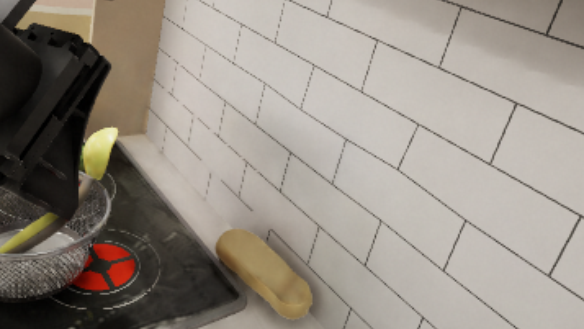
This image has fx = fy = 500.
length of the tan bread near (278, 287) (centimeters): 9.6
the silver wire mesh container near (62, 243) camera distance (centimeters): 39.8
grip width for the tan bread near (278, 287) (centimeters): 3.3
camera range to the yellow green spoon near (98, 139) (centimeters): 38.0
